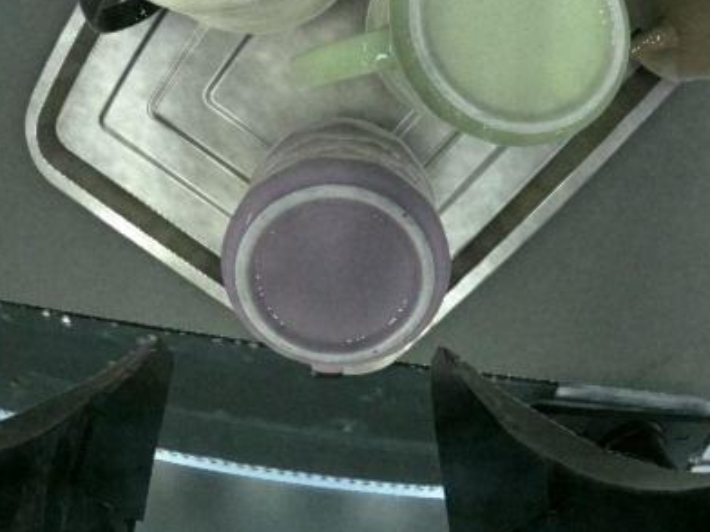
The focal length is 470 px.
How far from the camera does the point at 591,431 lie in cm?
28.8

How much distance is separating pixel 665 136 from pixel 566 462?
0.23m

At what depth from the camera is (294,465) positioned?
324 mm

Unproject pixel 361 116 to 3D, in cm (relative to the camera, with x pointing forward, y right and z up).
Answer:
(22.0, 0.4, 7.3)

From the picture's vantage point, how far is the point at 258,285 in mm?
164

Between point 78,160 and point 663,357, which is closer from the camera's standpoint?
point 78,160

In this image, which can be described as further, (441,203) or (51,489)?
(441,203)

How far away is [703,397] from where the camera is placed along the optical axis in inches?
11.95

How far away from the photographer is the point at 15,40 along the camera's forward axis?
0.19 meters

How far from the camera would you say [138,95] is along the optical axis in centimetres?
21.1

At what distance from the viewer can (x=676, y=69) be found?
0.558 ft

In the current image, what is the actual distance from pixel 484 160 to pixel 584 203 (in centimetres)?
6.5

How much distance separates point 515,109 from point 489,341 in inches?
6.86

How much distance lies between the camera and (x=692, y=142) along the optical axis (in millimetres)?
220

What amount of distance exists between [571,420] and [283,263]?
236 millimetres

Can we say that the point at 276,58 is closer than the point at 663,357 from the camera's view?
Yes

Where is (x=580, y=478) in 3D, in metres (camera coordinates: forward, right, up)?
(0.062, 0.036, -0.032)
